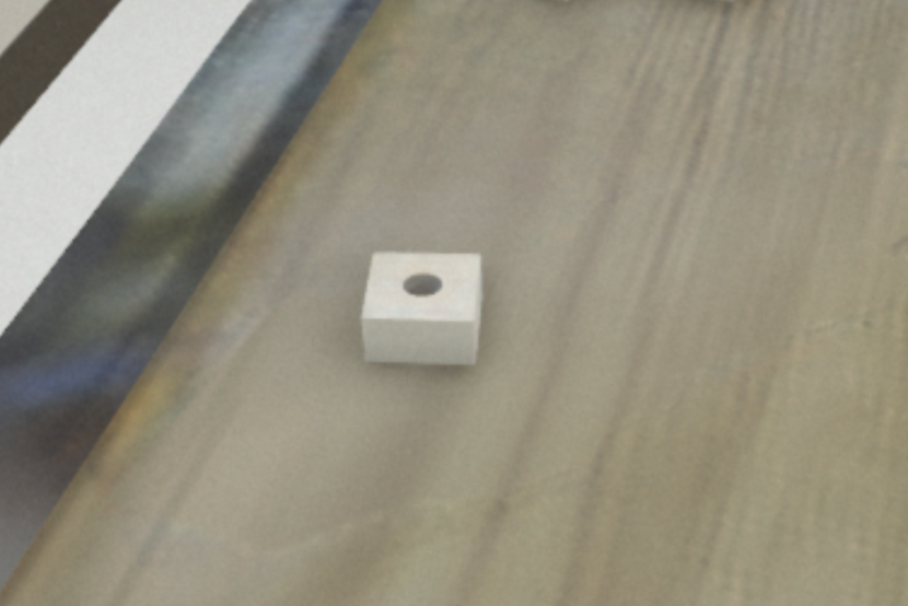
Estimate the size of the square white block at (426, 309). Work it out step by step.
True size ≈ 3.0 cm
Edges: (362, 309), (480, 309)
Size in the image = 480 − 362 = 118 px
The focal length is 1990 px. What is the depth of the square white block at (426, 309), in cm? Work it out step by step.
Distance from the camera = focal length × true size / size in the image = 1990 × 3.0 / 118 = 50.6 cm
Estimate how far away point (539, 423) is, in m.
0.501
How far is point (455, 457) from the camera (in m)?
0.491
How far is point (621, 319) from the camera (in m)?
0.535
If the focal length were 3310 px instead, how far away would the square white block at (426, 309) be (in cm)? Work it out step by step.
Distance from the camera = focal length × true size / size in the image = 3310 × 3.0 / 118 = 84.2 cm
